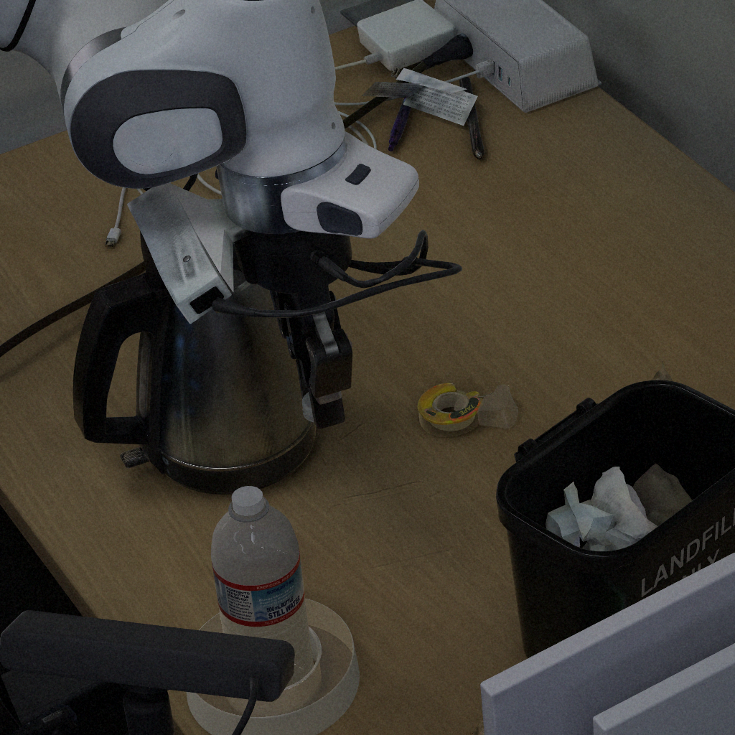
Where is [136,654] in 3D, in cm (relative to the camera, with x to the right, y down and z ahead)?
(-13.8, 17.1, 157.6)

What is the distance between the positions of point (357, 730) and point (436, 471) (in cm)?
29.4

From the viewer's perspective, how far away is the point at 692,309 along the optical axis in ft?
7.586

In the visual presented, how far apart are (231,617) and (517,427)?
0.394 metres

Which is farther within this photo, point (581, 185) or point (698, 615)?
point (581, 185)

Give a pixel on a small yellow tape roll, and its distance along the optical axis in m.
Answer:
(431, 401), 2.214 m

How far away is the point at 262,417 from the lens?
6.975ft

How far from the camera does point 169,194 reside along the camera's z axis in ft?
5.927

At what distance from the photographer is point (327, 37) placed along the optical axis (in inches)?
67.47

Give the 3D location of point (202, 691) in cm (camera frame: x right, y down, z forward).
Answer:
(-9.8, 19.3, 157.4)

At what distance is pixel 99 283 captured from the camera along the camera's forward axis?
2.411 meters

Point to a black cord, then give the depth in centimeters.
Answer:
[130,273], 239.4 centimeters

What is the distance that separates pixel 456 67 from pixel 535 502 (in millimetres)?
820

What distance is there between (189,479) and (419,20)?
70.3cm

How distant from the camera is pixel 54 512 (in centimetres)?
216.4

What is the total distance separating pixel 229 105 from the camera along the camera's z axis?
1683 mm

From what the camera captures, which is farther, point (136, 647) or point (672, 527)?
point (672, 527)

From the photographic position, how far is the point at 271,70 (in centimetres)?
168.3

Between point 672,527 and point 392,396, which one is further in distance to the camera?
point 392,396
